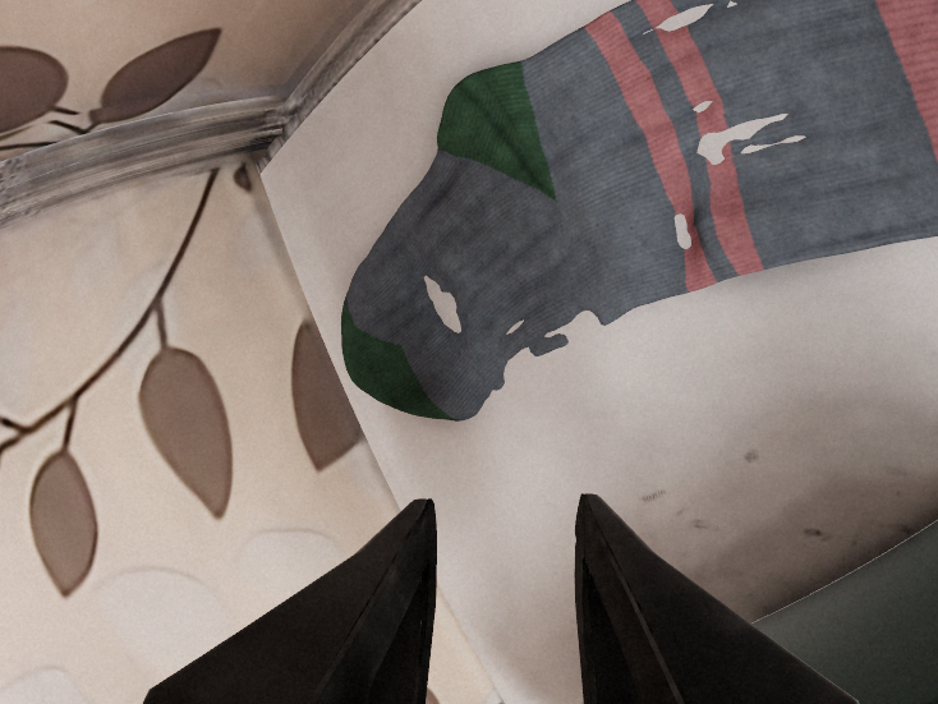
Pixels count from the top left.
how much do we shift the wrist sideways to center the fingers on the blue sock seen at 605,193
A) right 3.3 cm
B) left 3.3 cm
A) right 3.3 cm

Distance from the jaw tips to the blue sock seen at 605,193 along the approach axis?
A) 8.6 cm
B) 12.5 cm
C) 18.0 cm
D) 26.1 cm
A) 8.6 cm

With depth held fixed, what translation aligns the gripper with point 191,524?
A) left 19.4 cm, up 12.3 cm
B) right 19.4 cm, down 12.3 cm
C) left 19.4 cm, down 12.3 cm
D) right 19.4 cm, up 12.3 cm
C) left 19.4 cm, down 12.3 cm

Shift needed to aim at point 380,82, excluding any forward motion?
A) left 5.4 cm, down 10.8 cm
B) left 5.4 cm, up 10.8 cm
C) right 5.4 cm, up 10.8 cm
D) right 5.4 cm, down 10.8 cm
B) left 5.4 cm, up 10.8 cm

How far should the fingers shift up or down, in the wrist frame, to be in line with the blue sock seen at 605,193?
A) down 6.2 cm
B) up 6.2 cm
B) up 6.2 cm

